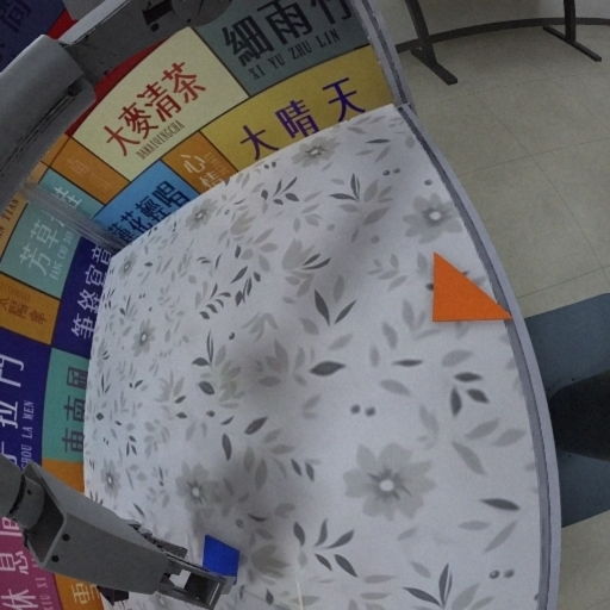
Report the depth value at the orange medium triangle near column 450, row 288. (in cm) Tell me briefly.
It's roughly 24.2 cm from the lens.
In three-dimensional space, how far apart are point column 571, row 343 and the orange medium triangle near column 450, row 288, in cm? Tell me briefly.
About 58.1 cm, straight-line.
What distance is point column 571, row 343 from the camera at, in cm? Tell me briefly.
Depth: 51.1 cm.
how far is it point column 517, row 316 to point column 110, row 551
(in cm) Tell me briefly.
It's about 36.0 cm.
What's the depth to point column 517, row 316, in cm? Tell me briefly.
It's 22.7 cm away.
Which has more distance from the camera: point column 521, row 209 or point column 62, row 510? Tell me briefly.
Looks like point column 521, row 209.
